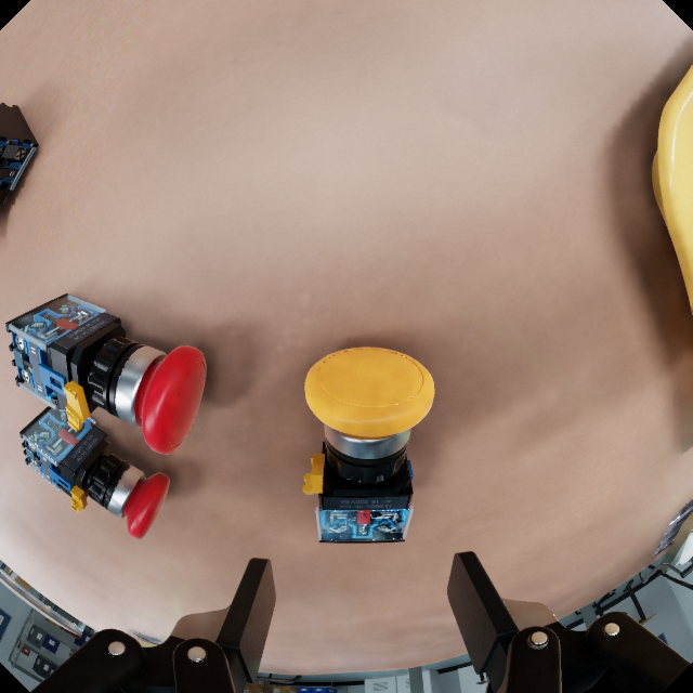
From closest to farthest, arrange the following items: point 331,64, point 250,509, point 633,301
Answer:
point 331,64
point 633,301
point 250,509

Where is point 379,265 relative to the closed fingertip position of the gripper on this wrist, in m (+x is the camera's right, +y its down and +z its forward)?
(0.005, -0.102, 0.011)

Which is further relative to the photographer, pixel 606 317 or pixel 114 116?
pixel 606 317

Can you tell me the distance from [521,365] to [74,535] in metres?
0.392

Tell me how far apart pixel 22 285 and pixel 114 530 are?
0.193 meters

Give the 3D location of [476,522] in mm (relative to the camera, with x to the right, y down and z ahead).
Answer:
(76, 103, 158)

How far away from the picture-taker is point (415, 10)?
63mm

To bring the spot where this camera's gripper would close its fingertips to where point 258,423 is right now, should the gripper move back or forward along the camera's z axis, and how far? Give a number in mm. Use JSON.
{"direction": "forward", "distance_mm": 37}

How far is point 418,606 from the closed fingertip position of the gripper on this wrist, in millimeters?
208

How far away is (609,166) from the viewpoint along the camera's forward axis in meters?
0.081

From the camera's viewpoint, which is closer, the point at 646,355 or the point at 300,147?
the point at 300,147

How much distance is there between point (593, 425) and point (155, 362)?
7.83 inches

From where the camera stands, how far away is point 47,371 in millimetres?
76

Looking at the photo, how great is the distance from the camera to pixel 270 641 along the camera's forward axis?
28.3 cm

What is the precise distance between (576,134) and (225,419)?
17.9cm

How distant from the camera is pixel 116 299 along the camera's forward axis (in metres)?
0.105

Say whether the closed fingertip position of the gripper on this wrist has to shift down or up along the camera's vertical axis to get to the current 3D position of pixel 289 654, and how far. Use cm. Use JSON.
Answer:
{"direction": "down", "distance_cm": 38.1}

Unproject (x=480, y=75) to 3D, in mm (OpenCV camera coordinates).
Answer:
(44, -89, 73)

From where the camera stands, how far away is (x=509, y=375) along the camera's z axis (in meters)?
0.118

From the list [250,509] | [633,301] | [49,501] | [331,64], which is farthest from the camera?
[49,501]

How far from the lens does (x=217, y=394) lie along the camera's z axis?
0.122 metres

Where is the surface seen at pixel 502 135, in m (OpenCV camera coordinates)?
(0.051, -0.069, 0.082)

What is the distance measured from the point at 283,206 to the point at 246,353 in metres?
0.054

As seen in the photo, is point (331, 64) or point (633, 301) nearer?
point (331, 64)

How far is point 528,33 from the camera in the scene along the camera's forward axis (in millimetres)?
62

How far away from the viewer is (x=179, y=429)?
94 millimetres
